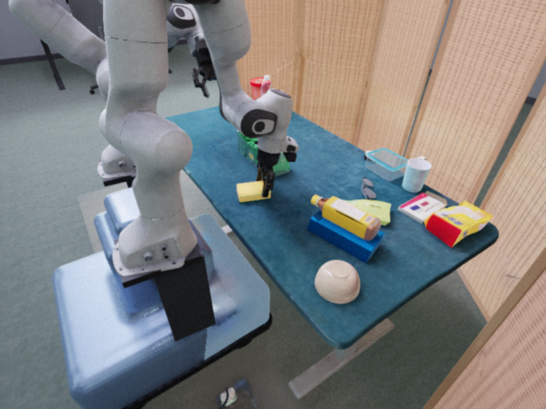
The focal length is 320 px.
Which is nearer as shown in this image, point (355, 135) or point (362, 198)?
point (362, 198)

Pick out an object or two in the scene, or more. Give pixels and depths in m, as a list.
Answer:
- light blue mug (417,177): 1.106 m
- blue box (343,238): 0.898 m
- yellow sponge (252,194): 1.075 m
- white bowl (333,289): 0.768 m

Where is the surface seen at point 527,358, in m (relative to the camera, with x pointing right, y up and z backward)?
(0.538, -0.326, -0.681)

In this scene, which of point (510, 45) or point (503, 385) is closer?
point (503, 385)

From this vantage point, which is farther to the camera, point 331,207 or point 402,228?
point 402,228

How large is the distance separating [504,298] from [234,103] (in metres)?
1.357

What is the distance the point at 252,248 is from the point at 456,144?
1251 mm

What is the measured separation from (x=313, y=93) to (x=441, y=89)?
2.484 feet

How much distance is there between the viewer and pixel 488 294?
1.485 metres

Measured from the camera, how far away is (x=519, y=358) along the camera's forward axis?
70.4 centimetres

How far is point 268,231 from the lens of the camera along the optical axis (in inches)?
38.61

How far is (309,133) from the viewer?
4.992 feet

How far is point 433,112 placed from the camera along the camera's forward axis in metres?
1.673

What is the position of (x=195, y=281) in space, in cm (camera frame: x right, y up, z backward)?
(-22.8, -22.6, -94.0)

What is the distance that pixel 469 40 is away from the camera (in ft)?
4.647

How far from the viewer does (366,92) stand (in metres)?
2.084

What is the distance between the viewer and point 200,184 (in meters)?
1.173

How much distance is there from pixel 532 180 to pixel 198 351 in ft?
4.705
